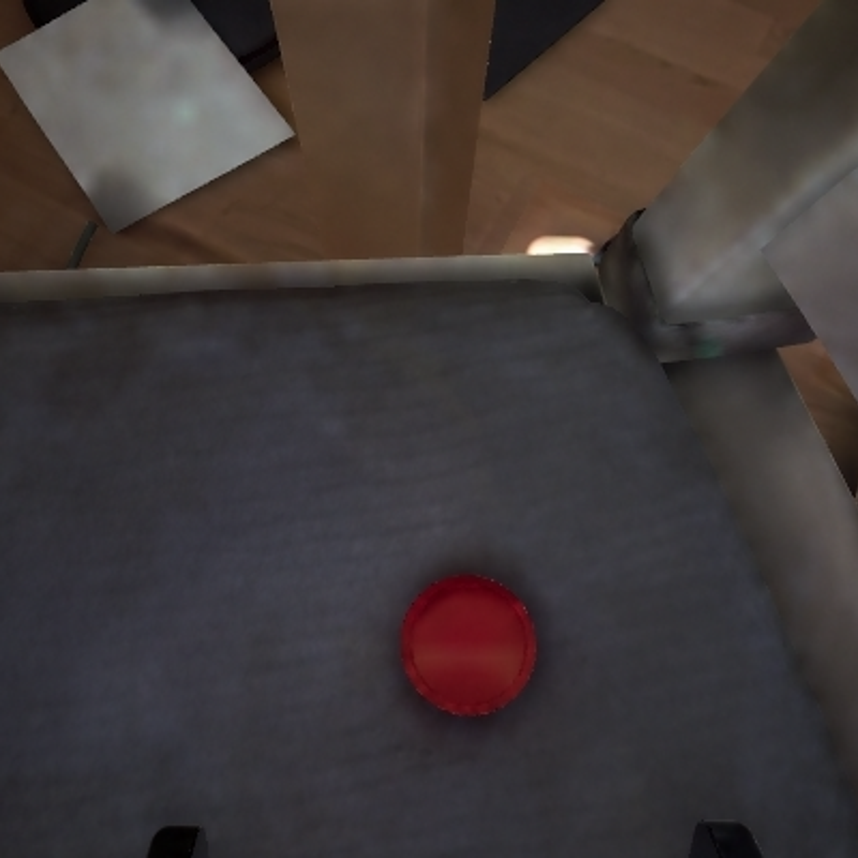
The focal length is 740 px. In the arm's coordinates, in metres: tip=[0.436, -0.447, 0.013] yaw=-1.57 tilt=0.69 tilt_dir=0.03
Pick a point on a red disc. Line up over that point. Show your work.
Red disc: at (472, 657)
Spot straight below the gripper: (433, 765)
Error right in the picture ≈ 0.010 m
Error up in the picture ≈ 0.025 m
Picture right, in the arm's axes = (cos(yaw), sin(yaw)) = (cos(-1.57), sin(-1.57)) = (0.001, -1.000)
Picture up, in the arm's axes = (-sin(yaw), cos(yaw)) = (1.000, 0.001)
Move = error right × picture right + error up × picture up = 0.010 × (0.001, -1.000) + 0.025 × (1.000, 0.001) = (0.025, -0.010) m
New position = tip + move = (0.436, -0.447) + (0.025, -0.010) = (0.461, -0.457) m
Distance to move = √(0.025² + (-0.010)²) = 0.027 m
Lined up before moving (within 0.02 m)? 0.027 ≥ 0.02, so no
